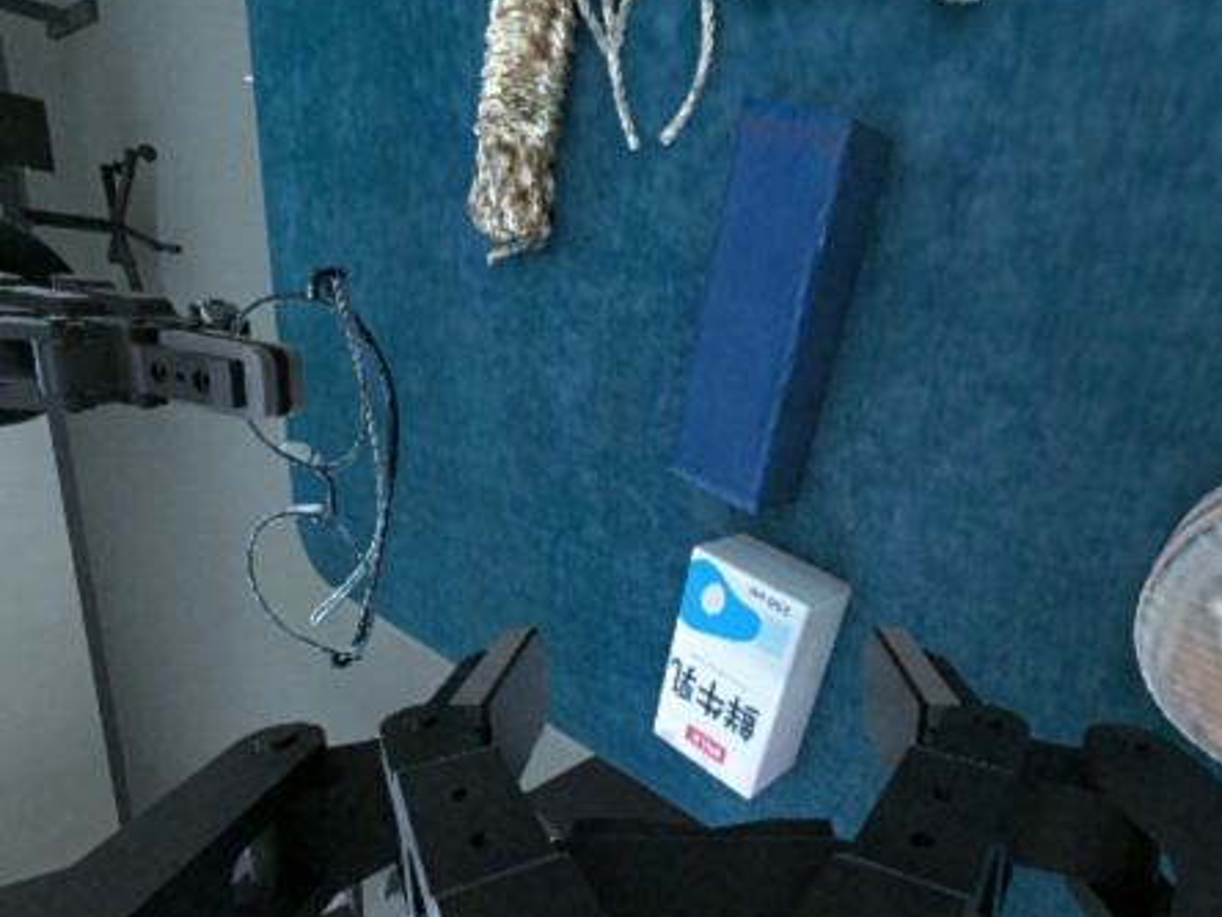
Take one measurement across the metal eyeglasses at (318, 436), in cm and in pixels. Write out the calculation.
Real size ≈ 12.6 cm
Endpoints: (307, 294), (338, 668)
Apparent size = √((338 - 307)² + (668 - 294)²) = 375 px
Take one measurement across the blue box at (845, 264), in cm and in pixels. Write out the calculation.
Real size ≈ 15.2 cm
Endpoints: (784, 506), (880, 130)
Apparent size = √((880 - 784)² + (506 - 130)²) = 388 px
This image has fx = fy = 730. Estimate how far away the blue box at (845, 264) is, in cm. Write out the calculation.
Depth = focal length × real size / apparent size = 730 × 15.2 / 388 = 28.6 cm
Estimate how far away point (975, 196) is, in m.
0.269
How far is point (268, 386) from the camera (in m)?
0.218
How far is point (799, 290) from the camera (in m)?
0.280
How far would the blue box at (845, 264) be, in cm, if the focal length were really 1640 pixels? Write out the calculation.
Depth = focal length × real size / apparent size = 1640 × 15.2 / 388 = 64.2 cm
